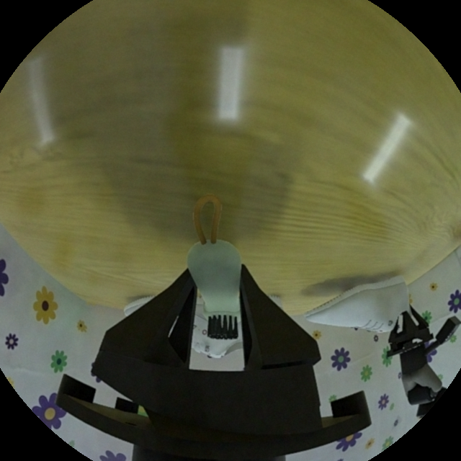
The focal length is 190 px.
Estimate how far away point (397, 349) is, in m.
0.189
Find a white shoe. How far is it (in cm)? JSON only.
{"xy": [372, 306], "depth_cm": 20.3}
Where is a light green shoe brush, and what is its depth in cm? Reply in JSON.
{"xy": [209, 278], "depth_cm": 9.5}
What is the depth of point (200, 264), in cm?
8.3
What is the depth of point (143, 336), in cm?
4.9
